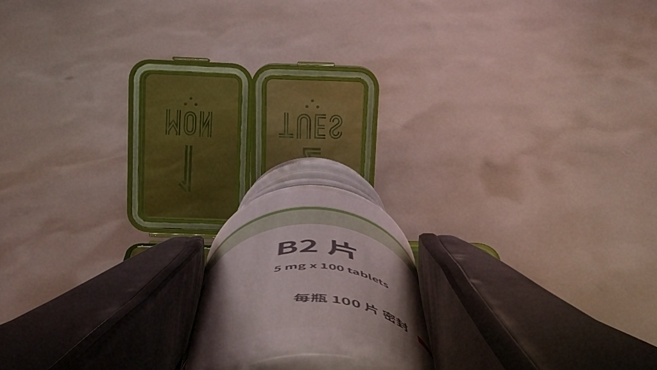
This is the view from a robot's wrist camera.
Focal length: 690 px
Q1. I'd like to know which is nearer the camera: the point at (502, 275) or the point at (49, 176).
A1. point at (502, 275)

Q2. How much distance separates the camera from the point at (373, 296), in centimetres? Just the number.
A2. 7.1

Q3. Under 10 cm from the camera, the point at (538, 132)?
A3. No

Q4. Give the depth of the point at (316, 309) relative to the camera. Measure in centimetres. Just the number.
A4. 6.7

Q5. Depth to the point at (230, 36), please. Measure in centimetres. Just the number.
A5. 30.0

Q6. how far away is the point at (653, 137) from the camera in this shot
Measure in centimetres. Just the number.
A6. 24.9

